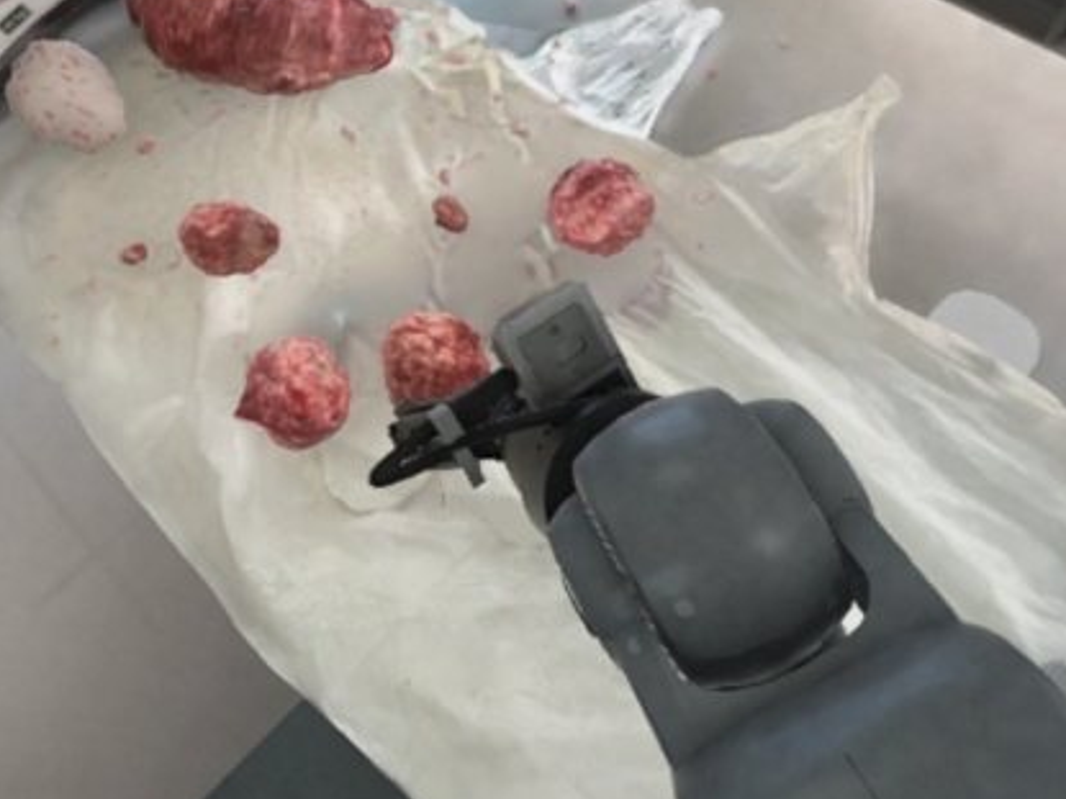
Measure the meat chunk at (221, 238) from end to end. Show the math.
Real size: about 8.0 cm
Edge pixels: (179, 238), (279, 238)
Size in the image = 279 - 179 = 100 px
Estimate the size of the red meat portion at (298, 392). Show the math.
Real size: about 7.6 cm
Edge pixels: (250, 362), (344, 421)
Size in the image = sqrt((344 - 250)^2 + (421 - 362)^2) = 111 px
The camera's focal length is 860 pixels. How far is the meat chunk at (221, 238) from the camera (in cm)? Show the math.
Depth = focal length * real size / size in the image = 860 * 8.0 / 100 = 68.8 cm
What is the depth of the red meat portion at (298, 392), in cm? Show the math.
Depth = focal length * real size / size in the image = 860 * 7.6 / 111 = 58.9 cm
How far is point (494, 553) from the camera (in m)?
0.557
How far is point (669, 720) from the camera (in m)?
0.236
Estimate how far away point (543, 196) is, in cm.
68.2
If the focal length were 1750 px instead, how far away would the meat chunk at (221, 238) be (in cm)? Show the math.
Depth = focal length * real size / size in the image = 1750 * 8.0 / 100 = 140.0 cm
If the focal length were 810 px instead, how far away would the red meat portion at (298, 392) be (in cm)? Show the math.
Depth = focal length * real size / size in the image = 810 * 7.6 / 111 = 55.5 cm
